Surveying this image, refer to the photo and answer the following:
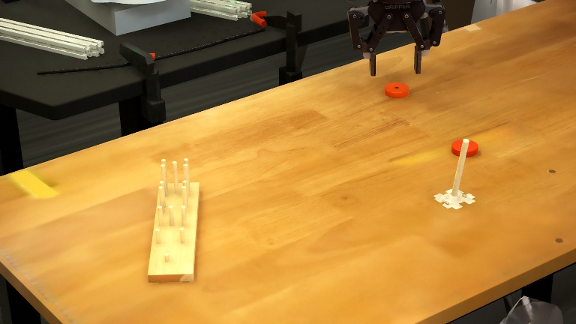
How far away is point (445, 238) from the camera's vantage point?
59.63 inches

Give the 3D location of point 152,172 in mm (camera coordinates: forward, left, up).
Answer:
(1677, 182, -14)

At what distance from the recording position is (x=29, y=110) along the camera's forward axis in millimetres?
1851

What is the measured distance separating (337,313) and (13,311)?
0.510 m

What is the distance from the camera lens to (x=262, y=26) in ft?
6.705

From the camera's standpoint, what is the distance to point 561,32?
207.6 cm

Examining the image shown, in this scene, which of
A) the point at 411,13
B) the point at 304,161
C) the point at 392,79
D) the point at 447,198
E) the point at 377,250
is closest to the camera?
the point at 377,250

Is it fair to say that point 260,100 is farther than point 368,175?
Yes

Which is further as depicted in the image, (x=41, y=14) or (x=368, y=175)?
(x=41, y=14)

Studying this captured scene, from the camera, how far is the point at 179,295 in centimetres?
141.8

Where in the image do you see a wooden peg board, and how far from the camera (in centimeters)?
[182, 211], 152.1 centimeters

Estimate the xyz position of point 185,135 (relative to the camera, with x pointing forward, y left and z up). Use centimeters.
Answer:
(177.1, 14.5, 3.8)

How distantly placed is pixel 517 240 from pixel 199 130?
50.7 cm

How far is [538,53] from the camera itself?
6.565 feet

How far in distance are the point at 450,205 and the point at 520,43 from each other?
54.8 cm

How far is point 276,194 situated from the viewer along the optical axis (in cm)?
161.6

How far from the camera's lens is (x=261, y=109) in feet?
6.033

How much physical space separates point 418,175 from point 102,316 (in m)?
0.489
